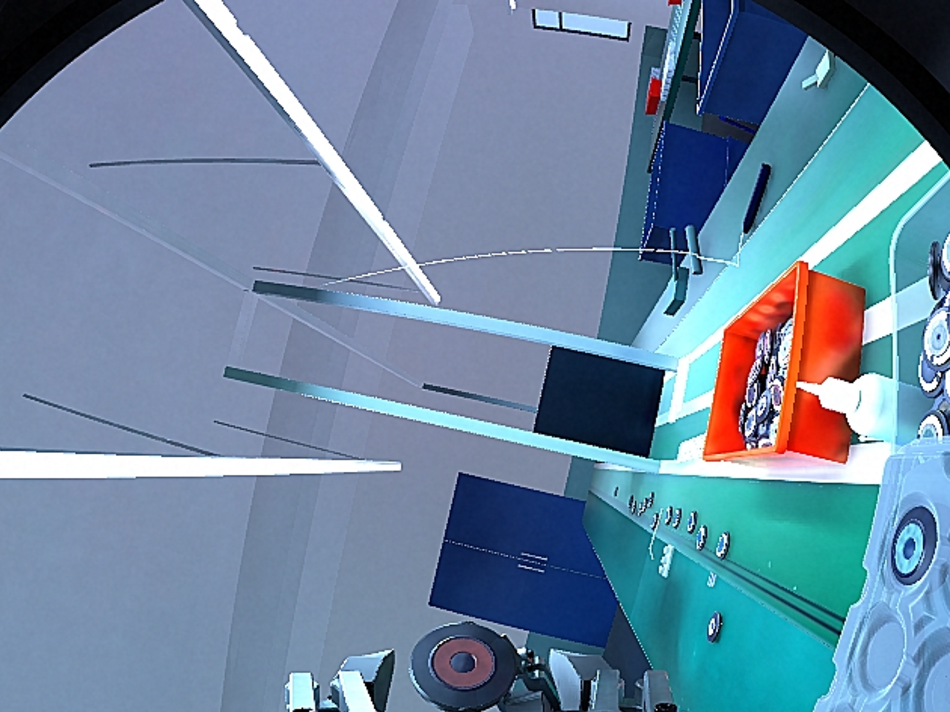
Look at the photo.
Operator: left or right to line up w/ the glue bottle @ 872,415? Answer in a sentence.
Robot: The side of the gripper that the glue bottle @ 872,415 is on is the right.
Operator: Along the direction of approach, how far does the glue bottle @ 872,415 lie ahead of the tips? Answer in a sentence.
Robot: The approach-axis offset between the TCP and the glue bottle @ 872,415 is 14.2cm.
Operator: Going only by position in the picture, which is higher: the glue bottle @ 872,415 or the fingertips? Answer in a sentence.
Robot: In the picture, the glue bottle @ 872,415 appears higher than the fingertips.
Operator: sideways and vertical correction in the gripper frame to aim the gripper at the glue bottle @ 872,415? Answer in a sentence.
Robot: The alignment correction needed for the glue bottle @ 872,415 in the end effector's frame is 32.3cm to the right and 11.8cm up.
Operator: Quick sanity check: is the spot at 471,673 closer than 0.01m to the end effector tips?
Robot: No
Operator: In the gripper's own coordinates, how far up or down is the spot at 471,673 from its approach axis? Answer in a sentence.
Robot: For the arm to point straight at the spot at 471,673, its up/down shift in the gripper frame is 1.8cm down.
